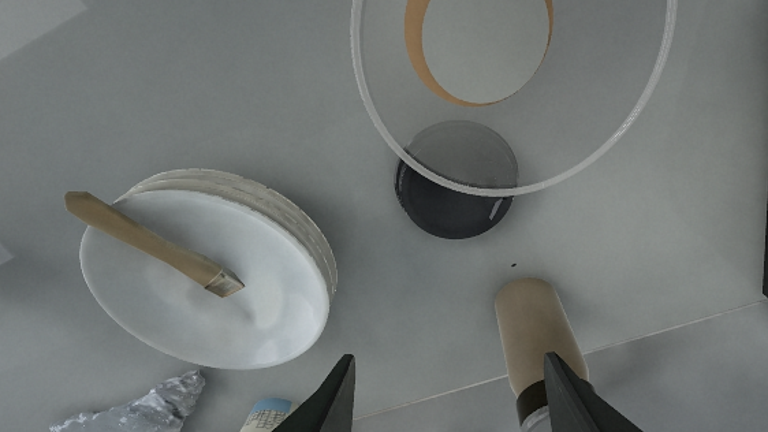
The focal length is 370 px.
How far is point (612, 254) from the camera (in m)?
0.314
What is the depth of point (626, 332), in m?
0.365
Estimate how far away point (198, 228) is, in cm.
25.6
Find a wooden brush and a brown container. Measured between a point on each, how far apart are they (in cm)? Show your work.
Wooden brush: at (112, 223), depth ≈ 21.8 cm
Brown container: at (528, 338), depth ≈ 27.0 cm
Gap across the image ≈ 26.8 cm
Depth gap = 27.0 - 21.8 = 5.2 cm
Straight-line distance = sqrt(gap across the image^2 + depth gap^2) = sqrt(26.8^2 + 5.2^2) = 27.3 cm
